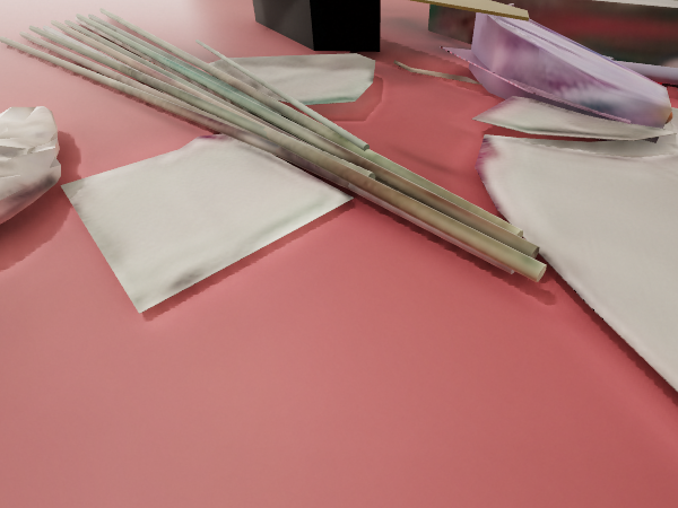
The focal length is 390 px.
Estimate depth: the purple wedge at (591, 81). 22.1 cm
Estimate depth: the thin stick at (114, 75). 34.2 cm
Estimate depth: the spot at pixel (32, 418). 11.5 cm
